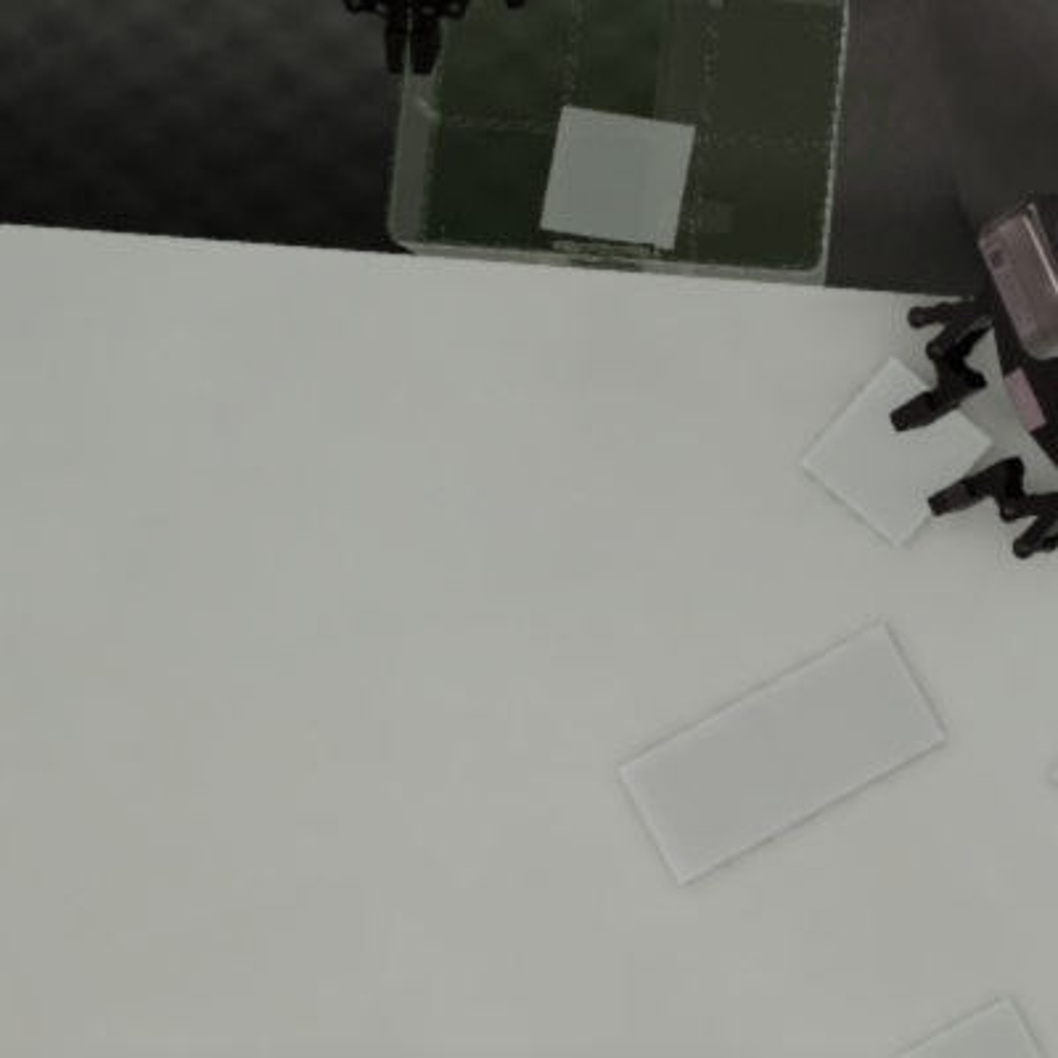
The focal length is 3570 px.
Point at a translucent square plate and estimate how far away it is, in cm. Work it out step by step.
Position in the image: (609, 175)
Endpoints: (550, 166), (684, 188)
Apparent span = sqrt((684 - 550)**2 + (188 - 166)**2) = 136 px
Actual span ~ 5.2 cm
Depth = focal length * actual span / apparent span = 3570 * 5.2 / 136 = 136.5 cm
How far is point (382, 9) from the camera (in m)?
1.290
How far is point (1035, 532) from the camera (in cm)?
119.5
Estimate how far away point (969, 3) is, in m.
1.256
